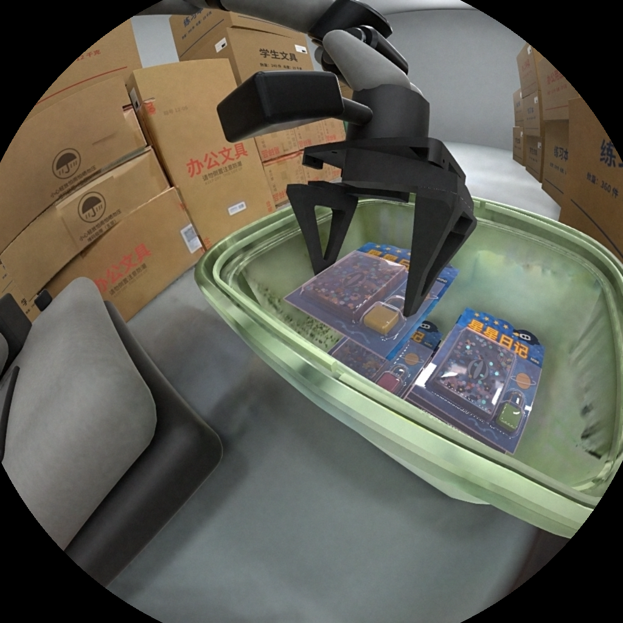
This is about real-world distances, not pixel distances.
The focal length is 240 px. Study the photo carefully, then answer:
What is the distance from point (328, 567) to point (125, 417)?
8.40 inches

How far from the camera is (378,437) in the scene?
6.2 centimetres

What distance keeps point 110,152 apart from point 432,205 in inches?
26.30

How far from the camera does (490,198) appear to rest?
65.2cm

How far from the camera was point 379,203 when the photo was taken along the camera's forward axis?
25.0 centimetres

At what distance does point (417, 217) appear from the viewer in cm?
10.1

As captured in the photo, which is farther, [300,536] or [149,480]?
[300,536]

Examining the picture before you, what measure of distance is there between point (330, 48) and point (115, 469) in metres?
0.323

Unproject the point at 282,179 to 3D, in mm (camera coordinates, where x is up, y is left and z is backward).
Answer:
(540, 118, -863)

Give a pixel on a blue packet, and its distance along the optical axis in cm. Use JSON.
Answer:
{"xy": [485, 386], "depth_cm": 13.5}

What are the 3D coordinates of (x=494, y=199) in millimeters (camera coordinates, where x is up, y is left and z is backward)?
(424, -690, -640)

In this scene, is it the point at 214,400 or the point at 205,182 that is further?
the point at 205,182

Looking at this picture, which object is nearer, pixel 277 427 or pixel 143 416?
pixel 143 416

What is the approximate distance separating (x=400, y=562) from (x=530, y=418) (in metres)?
0.174

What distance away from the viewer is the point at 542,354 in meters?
0.142

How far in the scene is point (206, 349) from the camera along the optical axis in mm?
374

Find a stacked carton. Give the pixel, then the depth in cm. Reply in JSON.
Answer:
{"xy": [61, 235], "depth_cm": 30.4}

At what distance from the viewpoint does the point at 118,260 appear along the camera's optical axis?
18.01 inches

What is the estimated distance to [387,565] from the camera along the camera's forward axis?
0.379ft
